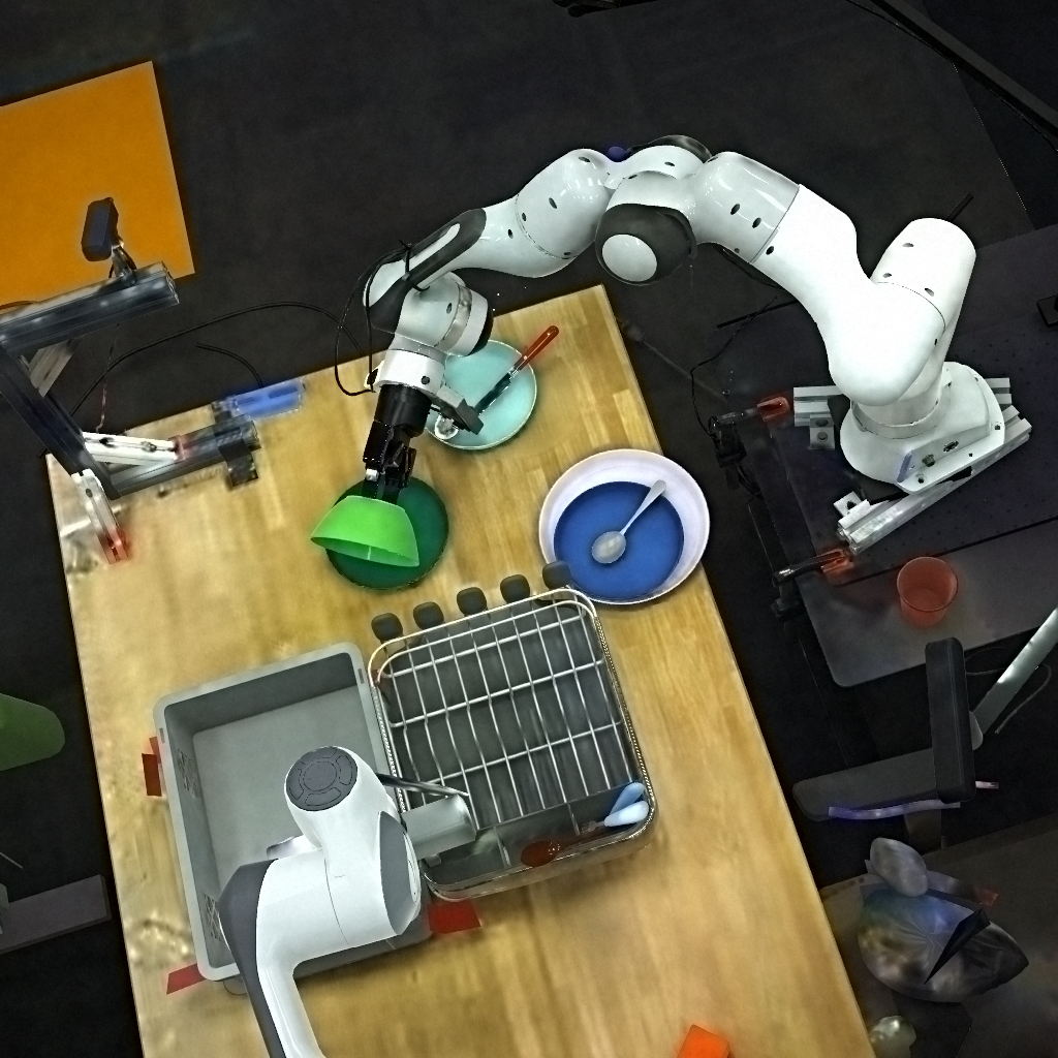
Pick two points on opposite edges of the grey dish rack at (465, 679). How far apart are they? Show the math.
Physical size ≈ 40.3 cm
Edge pixels: (463, 589), (551, 876)
Size in the image = √((551 − 463)² + (876 − 589)²) = 300 px
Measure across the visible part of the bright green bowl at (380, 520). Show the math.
Physical size ≈ 13.2 cm
Edge pixels: (322, 518), (415, 539)
Size in the image = √((415 − 322)² + (539 − 518)²) = 95 px
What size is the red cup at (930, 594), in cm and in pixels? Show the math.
Physical size ≈ 7.8 cm
Edge pixels: (898, 573), (948, 606)
Size in the image = √((948 − 898)² + (606 − 573)²) = 60 px
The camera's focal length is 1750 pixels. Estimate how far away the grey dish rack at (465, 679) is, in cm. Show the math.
Depth = focal length × physical size / size in the image = 1750 × 40.3 / 300 = 235.1 cm
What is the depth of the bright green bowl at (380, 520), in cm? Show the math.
Depth = focal length × physical size / size in the image = 1750 × 13.2 / 95 = 243.2 cm
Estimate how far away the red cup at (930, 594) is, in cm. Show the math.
Depth = focal length × physical size / size in the image = 1750 × 7.8 / 60 = 227.5 cm
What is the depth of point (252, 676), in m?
2.356
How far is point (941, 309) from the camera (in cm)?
208.7
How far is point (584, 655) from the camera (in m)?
2.406
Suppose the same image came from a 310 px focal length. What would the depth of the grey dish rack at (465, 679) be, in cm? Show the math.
Depth = focal length × physical size / size in the image = 310 × 40.3 / 300 = 41.6 cm
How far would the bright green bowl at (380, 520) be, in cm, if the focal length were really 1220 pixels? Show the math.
Depth = focal length × physical size / size in the image = 1220 × 13.2 / 95 = 169.5 cm
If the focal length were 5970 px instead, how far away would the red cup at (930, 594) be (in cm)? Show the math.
Depth = focal length × physical size / size in the image = 5970 × 7.8 / 60 = 776.1 cm
